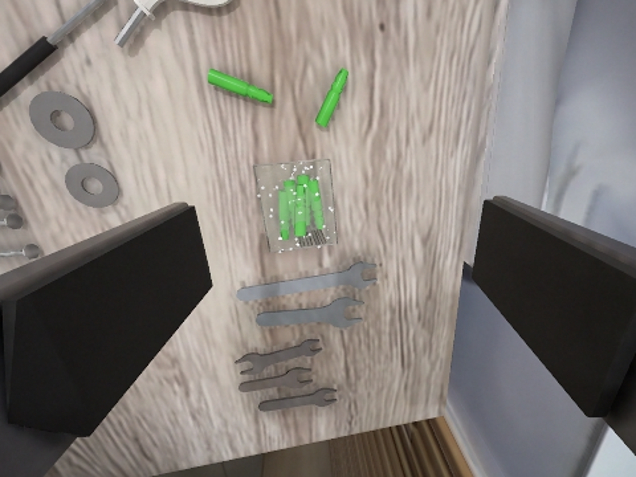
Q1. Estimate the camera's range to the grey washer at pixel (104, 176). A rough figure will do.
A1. About 15 cm

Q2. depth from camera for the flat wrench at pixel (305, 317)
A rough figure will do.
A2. About 19 cm

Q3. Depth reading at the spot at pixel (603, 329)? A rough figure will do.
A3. About 4 cm

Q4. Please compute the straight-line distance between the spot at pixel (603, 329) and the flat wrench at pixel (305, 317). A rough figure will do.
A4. About 16 cm

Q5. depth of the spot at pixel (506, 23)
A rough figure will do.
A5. About 13 cm

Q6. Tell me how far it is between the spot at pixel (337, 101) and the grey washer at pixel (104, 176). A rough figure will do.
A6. About 12 cm

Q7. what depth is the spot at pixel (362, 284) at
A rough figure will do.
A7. About 18 cm

